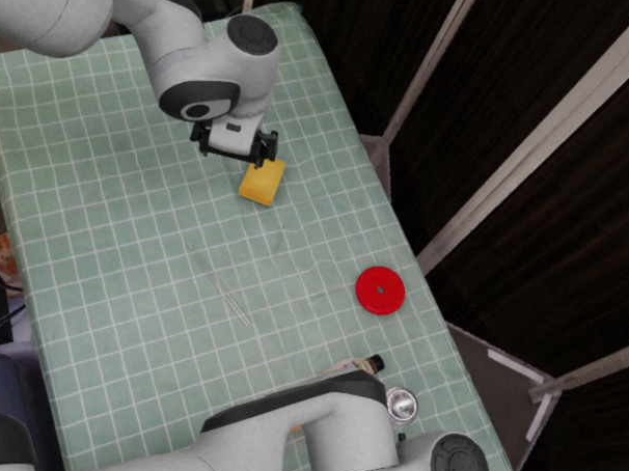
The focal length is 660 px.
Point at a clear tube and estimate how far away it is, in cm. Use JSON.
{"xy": [216, 283], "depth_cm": 119.3}
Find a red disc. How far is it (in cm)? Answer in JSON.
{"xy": [375, 280], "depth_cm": 126.5}
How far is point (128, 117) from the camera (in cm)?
131.7
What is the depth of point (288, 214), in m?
1.301
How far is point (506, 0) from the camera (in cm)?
131.6
